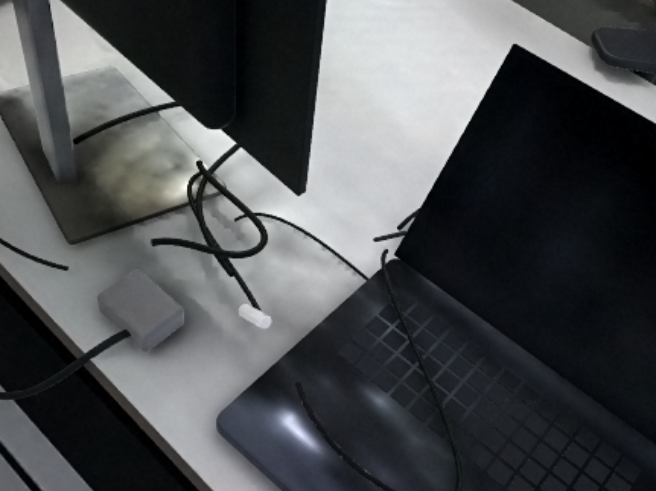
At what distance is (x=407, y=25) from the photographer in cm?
98.8

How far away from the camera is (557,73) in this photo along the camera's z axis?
0.602 metres

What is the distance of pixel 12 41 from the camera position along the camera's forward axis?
85.6 centimetres

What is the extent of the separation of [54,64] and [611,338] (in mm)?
508

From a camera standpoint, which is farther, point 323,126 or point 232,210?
point 323,126

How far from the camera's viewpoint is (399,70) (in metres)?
0.923

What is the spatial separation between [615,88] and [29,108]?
0.696m

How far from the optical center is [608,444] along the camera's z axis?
614mm

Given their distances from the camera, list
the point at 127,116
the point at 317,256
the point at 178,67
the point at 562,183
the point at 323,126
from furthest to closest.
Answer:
the point at 323,126, the point at 127,116, the point at 317,256, the point at 562,183, the point at 178,67

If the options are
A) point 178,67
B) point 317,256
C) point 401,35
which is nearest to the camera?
point 178,67

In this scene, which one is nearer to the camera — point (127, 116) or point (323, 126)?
point (127, 116)

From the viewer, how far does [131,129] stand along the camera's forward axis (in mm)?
783

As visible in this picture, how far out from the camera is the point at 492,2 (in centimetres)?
105.2

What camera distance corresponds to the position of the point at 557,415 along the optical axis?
0.625 metres

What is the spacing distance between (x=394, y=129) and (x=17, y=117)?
399mm

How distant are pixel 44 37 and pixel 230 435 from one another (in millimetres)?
344

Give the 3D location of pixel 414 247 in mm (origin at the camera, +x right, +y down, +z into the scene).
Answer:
(80, 2, 695)

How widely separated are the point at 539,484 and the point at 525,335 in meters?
0.130

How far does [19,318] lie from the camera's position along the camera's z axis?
969mm

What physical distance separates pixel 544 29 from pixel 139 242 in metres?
0.637

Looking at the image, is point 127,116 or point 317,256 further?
point 127,116

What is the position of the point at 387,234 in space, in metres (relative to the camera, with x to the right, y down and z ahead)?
(0.057, -0.010, 0.732)

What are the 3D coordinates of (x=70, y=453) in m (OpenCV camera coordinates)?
(-0.296, 0.240, 0.864)
